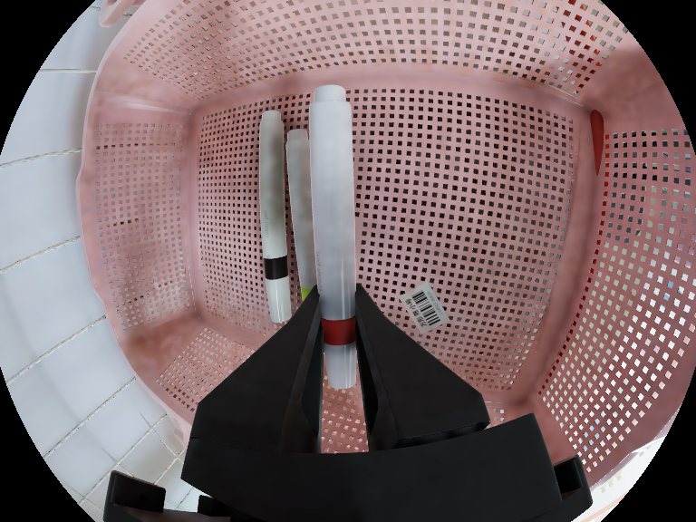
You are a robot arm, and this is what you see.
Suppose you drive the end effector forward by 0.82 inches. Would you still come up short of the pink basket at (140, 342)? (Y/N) N
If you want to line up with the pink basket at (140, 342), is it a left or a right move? left
